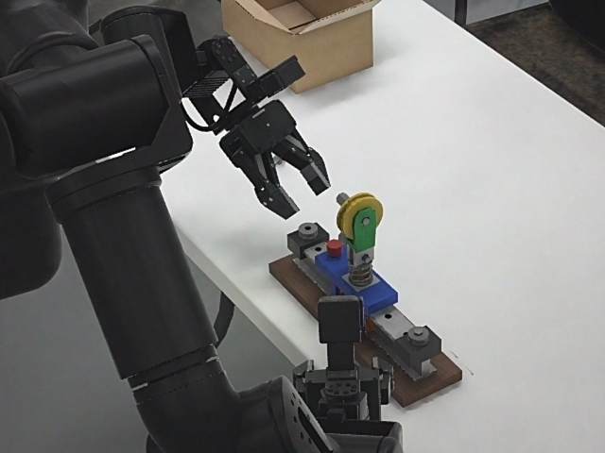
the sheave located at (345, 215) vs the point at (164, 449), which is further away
The sheave located at (345, 215)

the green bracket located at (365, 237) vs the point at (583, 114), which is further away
The point at (583, 114)

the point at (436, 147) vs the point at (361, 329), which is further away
The point at (436, 147)

